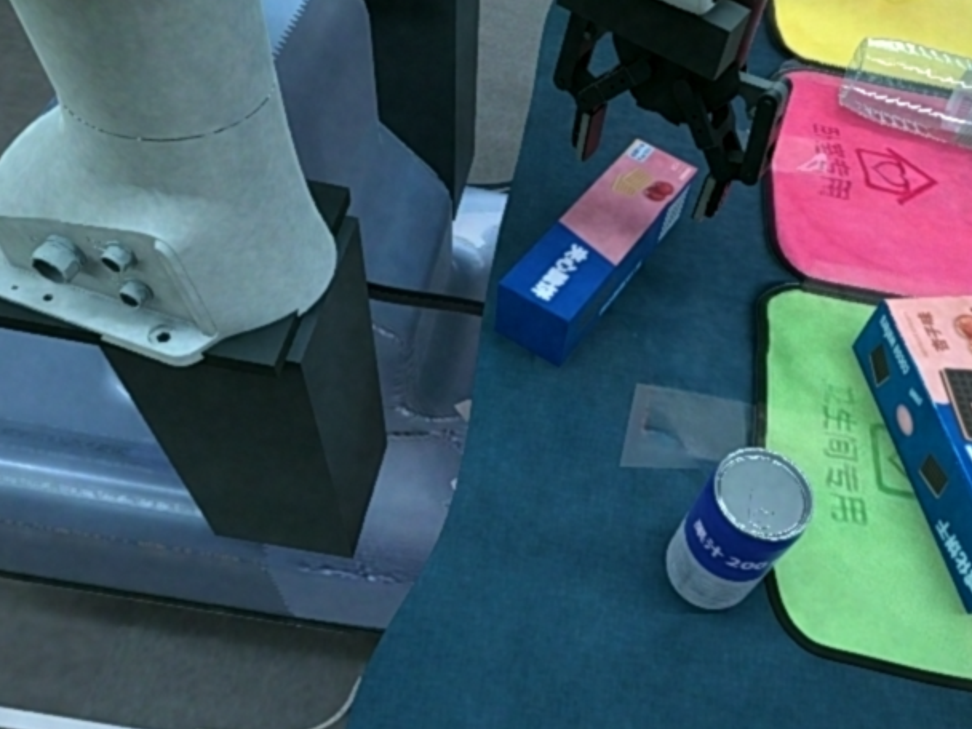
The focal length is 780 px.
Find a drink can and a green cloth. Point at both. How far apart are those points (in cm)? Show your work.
Drink can: at (715, 555), depth ≈ 40.0 cm
Green cloth: at (848, 568), depth ≈ 48.4 cm
Offset across the image ≈ 10.0 cm
Depth offset = 48.4 - 40.0 = 8.4 cm
Straight-line distance = √(offset across the image² + depth offset²) = √(10.0² + 8.4²) = 13.1 cm
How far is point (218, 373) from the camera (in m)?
0.53
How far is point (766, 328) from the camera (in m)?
0.58
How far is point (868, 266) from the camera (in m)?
0.63
